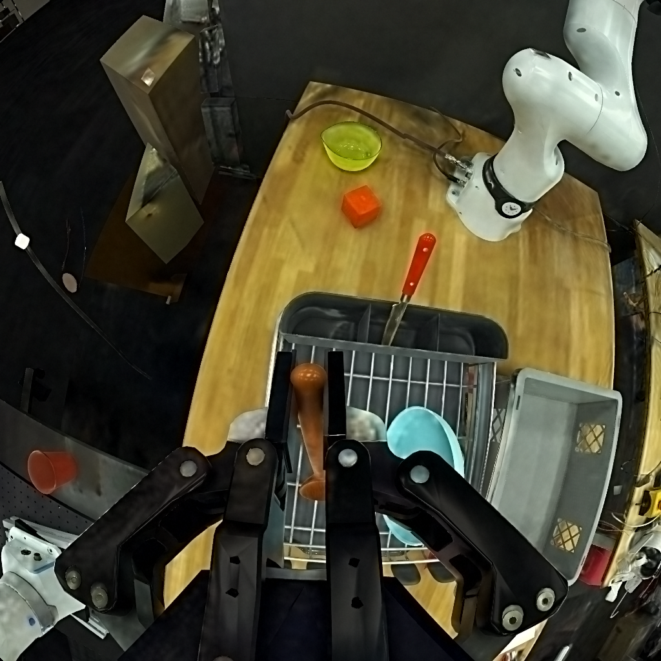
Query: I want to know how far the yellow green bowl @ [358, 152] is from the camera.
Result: About 61.3 cm
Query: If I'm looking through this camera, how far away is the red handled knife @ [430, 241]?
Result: About 30.4 cm
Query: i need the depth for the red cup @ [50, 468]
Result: About 41.0 cm
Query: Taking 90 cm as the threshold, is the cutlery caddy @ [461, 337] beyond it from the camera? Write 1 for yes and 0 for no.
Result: 0
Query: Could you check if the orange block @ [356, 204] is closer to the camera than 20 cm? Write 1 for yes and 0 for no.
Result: 0
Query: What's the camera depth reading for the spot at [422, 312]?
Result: About 40.7 cm
